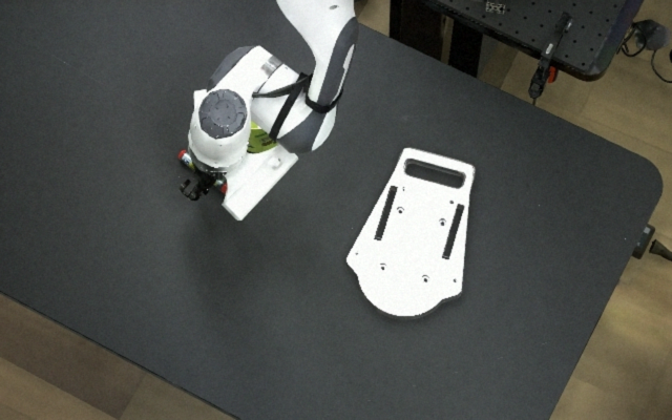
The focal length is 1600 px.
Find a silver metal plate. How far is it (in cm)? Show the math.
Location: (408, 251)
Edge pixels: (362, 228), (465, 240)
Apparent span = sqrt((465 - 362)^2 + (240 - 228)^2) = 104 px
Real span: about 16.6 cm
Distance = focal length * real span / apparent span = 1600 * 16.6 / 104 = 255.4 cm
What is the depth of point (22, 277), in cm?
256.0
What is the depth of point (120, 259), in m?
2.57
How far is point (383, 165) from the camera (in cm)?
262.1
